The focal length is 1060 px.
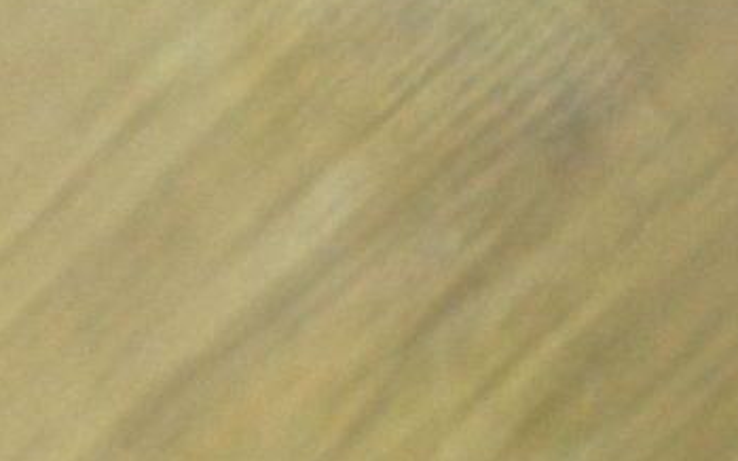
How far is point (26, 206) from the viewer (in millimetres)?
200

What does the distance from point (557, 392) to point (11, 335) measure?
0.10 m

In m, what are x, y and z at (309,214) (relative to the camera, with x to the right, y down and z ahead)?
(-0.011, -0.003, 0.199)

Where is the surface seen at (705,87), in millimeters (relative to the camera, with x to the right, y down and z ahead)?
(62, -26, 196)

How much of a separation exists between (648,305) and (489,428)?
0.04m

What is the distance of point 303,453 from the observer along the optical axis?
0.651 ft

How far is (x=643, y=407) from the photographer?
0.20m

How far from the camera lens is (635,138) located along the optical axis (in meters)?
0.20

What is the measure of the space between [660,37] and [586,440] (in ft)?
0.25

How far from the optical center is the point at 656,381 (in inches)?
7.73

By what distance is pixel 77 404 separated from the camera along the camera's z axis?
200 mm

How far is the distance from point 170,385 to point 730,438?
106 millimetres

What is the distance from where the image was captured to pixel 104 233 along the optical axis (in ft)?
0.66

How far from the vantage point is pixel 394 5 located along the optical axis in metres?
0.20

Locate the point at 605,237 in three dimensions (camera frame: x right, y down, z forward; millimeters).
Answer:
(44, 1, 197)

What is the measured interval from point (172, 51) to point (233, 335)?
5.4cm

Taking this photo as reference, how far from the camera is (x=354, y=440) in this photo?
19.8 centimetres

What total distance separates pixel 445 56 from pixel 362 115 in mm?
19
